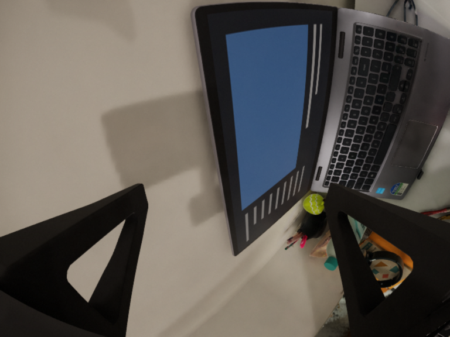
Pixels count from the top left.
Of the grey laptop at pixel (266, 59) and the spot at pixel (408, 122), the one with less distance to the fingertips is the grey laptop at pixel (266, 59).
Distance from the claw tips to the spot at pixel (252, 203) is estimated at 19.9 centimetres.
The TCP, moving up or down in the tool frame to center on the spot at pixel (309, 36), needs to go 8.6 centimetres up.
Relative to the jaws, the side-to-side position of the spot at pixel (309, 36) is 8.7 centimetres right.
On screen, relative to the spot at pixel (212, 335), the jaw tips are higher.
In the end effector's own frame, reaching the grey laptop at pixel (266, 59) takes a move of 3.2 centimetres right, 5.5 centimetres up and 12.4 centimetres forward.
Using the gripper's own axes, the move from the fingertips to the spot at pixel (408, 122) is 30.5 centimetres right, 1.0 centimetres down and 19.4 centimetres forward.
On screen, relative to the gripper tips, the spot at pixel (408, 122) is higher.
